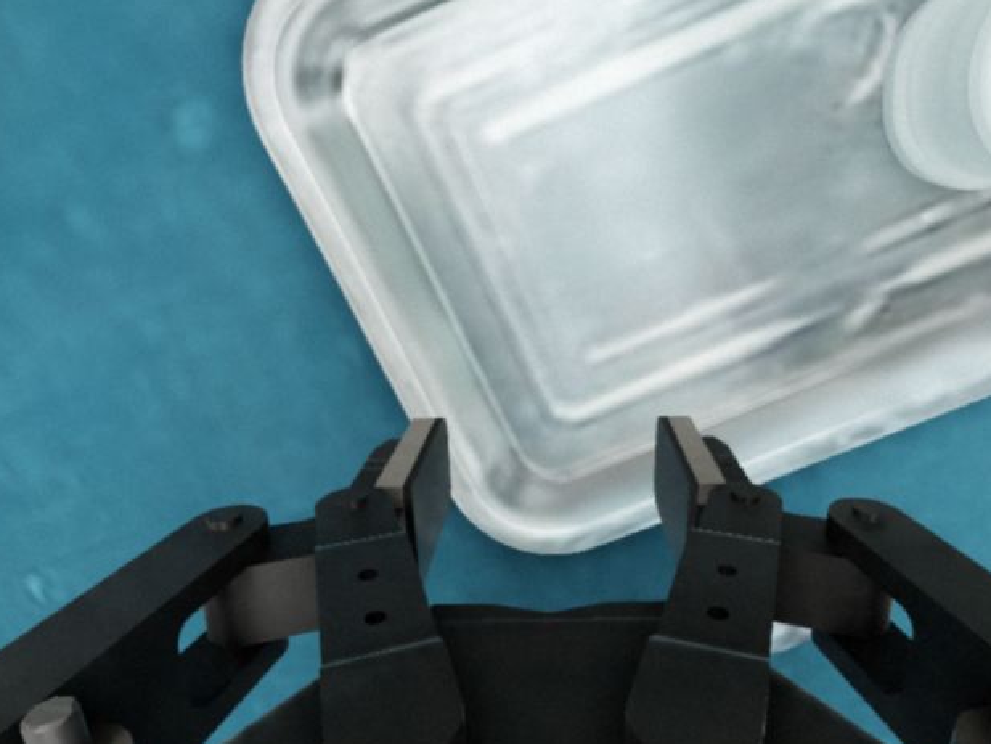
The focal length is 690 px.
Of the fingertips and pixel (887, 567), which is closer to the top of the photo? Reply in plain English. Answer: The fingertips are nearer the top of the photo than pixel (887, 567).
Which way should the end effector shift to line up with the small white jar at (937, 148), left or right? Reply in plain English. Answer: right
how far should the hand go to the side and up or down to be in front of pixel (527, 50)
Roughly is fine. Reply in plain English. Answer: 1 cm to the left and 9 cm up, then it's aligned.
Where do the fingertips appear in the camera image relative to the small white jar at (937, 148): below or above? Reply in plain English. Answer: The fingertips appear below the small white jar at (937, 148) in the camera image.
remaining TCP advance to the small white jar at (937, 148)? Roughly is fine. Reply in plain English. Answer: It's 6 cm.
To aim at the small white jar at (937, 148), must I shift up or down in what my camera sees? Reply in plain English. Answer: Move up in the image.
